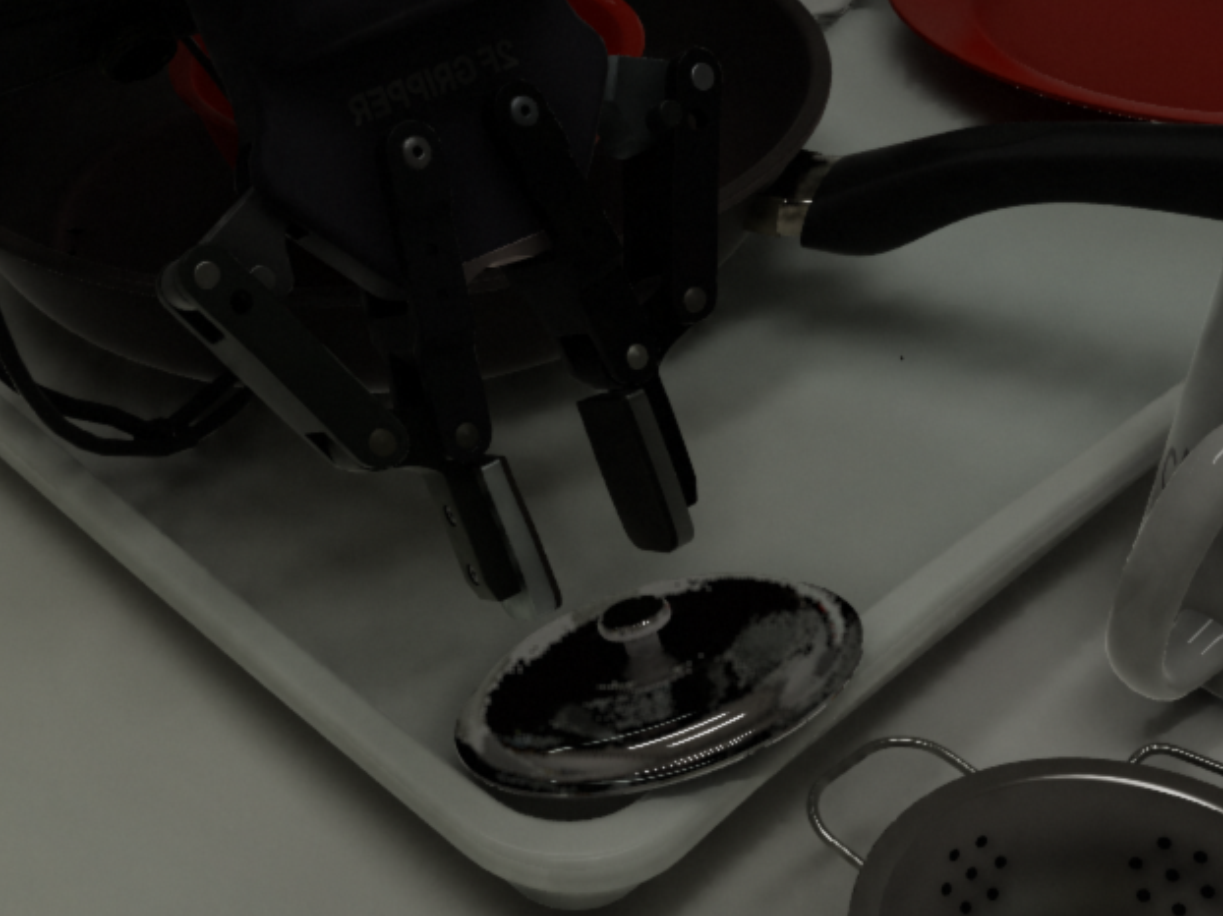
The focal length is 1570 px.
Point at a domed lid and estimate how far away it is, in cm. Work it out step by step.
Position in the image: (600, 685)
Opposite edges: (456, 751), (858, 617)
Size in pixels = √((858 − 456)² + (751 − 617)²) = 424 px
True size ≈ 9.6 cm
Distance = focal length × true size ÷ size in pixels = 1570 × 9.6 ÷ 424 = 35.5 cm
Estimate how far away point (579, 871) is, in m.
0.31
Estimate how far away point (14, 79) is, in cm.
38.1
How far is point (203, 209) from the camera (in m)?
0.57
